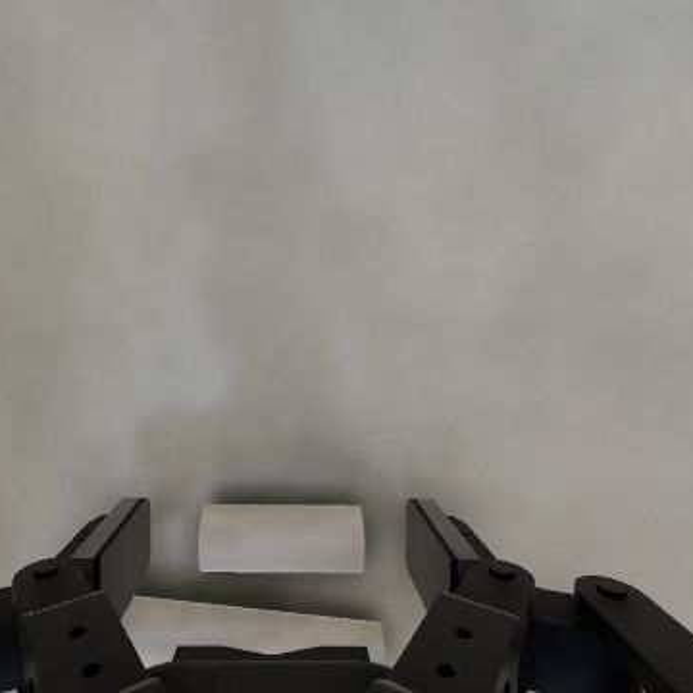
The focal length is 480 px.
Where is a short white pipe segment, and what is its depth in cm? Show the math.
Pixel: (264, 543)
Edge pixels: (198, 538), (363, 538)
Size in pixels = 363 - 198 = 165 px
Real size ~ 4.8 cm
Distance from the camera = focal length * real size / size in pixels = 480 * 4.8 / 165 = 14.0 cm
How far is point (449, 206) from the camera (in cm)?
14.9
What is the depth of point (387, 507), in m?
0.16
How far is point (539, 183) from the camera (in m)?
0.15
